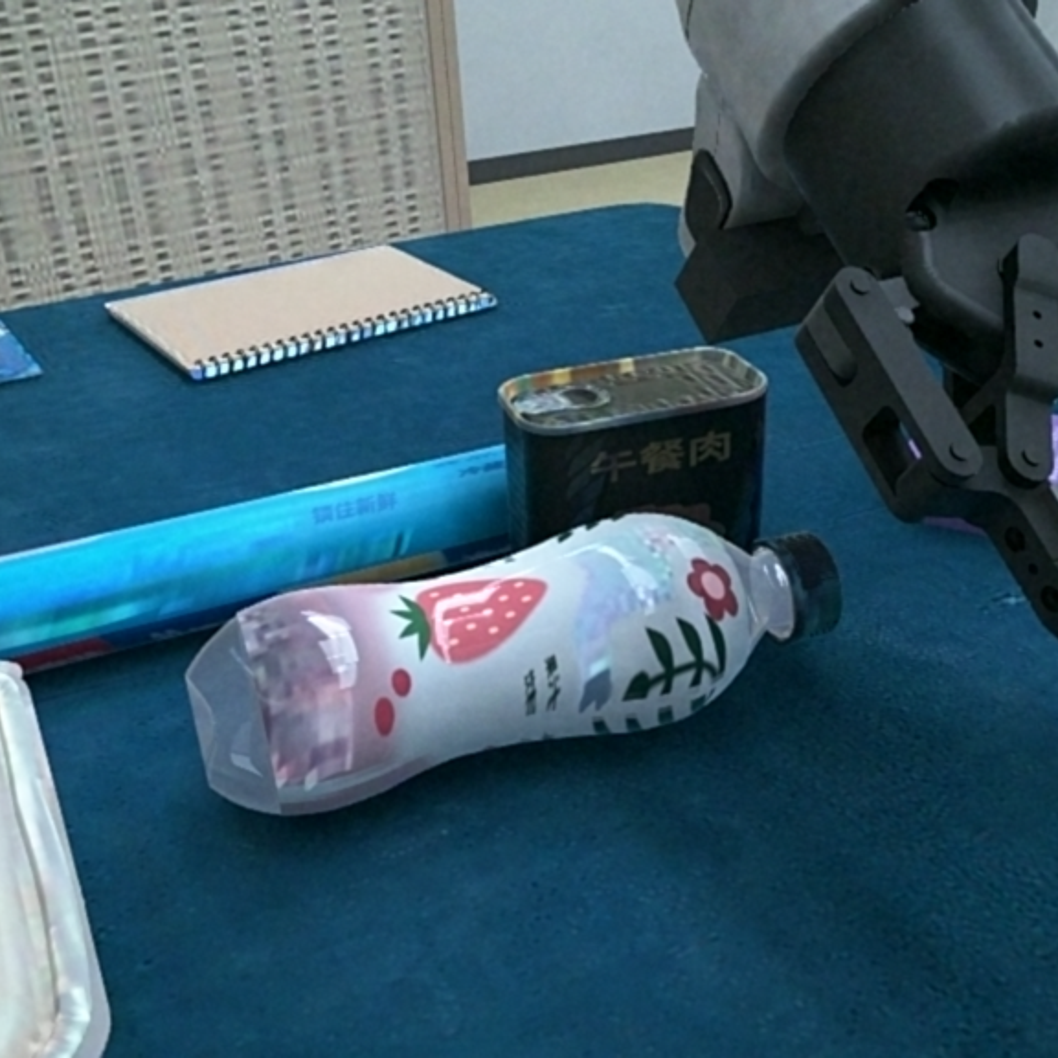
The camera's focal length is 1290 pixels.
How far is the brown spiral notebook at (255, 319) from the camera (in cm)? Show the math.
Actual size ≈ 20.8 cm
Edge pixels: (147, 342), (456, 277)
Size in the image = √((456 − 147)² + (342 − 277)²) = 316 px
Depth = focal length × actual size / size in the image = 1290 × 20.8 / 316 = 84.9 cm
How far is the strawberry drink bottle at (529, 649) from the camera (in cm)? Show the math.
Actual size ≈ 19.8 cm
Edge pixels: (196, 727), (791, 589)
Size in the image = √((791 − 196)² + (727 − 589)²) = 611 px
Depth = focal length × actual size / size in the image = 1290 × 19.8 / 611 = 41.8 cm
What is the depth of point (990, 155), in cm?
31.9
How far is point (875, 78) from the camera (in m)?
0.331
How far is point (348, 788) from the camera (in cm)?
38.5
